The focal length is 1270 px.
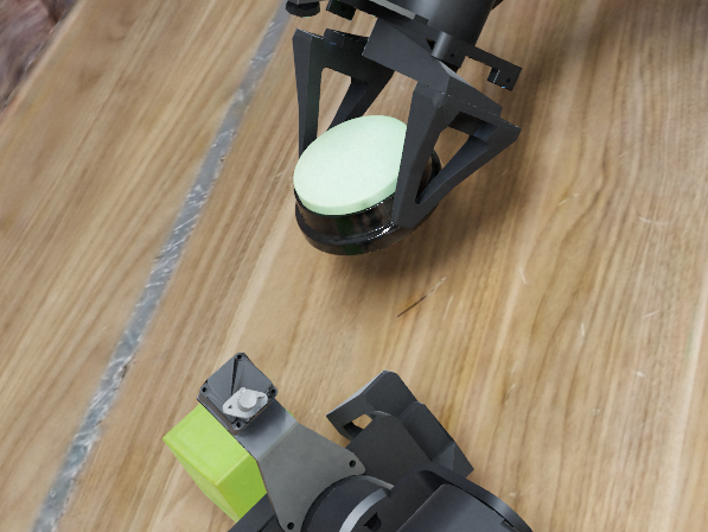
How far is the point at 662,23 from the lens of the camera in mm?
858

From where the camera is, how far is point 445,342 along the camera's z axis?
0.73 meters

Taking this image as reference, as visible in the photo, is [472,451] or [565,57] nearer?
[472,451]

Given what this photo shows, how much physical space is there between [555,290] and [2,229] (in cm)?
46.4

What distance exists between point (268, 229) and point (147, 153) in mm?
168

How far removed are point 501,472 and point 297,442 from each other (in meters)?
0.14

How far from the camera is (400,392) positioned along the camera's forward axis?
62.1cm

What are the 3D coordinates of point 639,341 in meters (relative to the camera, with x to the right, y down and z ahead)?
(0.151, 0.040, 0.679)

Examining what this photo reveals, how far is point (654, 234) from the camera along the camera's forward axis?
72.9 centimetres

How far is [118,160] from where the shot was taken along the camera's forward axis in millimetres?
986

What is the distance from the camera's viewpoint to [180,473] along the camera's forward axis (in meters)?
0.73

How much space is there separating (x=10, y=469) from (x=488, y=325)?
0.31 metres

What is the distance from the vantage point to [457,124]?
0.67 meters

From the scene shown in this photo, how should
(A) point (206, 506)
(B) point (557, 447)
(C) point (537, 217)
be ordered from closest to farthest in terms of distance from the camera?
1. (B) point (557, 447)
2. (A) point (206, 506)
3. (C) point (537, 217)

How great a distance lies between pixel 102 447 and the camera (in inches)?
30.33

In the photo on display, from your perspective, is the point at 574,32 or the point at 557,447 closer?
the point at 557,447

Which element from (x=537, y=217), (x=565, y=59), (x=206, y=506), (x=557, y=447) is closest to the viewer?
(x=557, y=447)

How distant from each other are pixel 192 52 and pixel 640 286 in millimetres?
494

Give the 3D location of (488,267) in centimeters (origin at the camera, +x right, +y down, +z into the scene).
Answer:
(7.9, 0.1, 75.8)

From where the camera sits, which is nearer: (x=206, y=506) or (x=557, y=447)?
(x=557, y=447)

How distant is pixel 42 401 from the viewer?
820 millimetres

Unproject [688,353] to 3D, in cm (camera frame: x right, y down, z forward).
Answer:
(17.2, 4.5, 66.2)

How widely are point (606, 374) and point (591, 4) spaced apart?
333mm
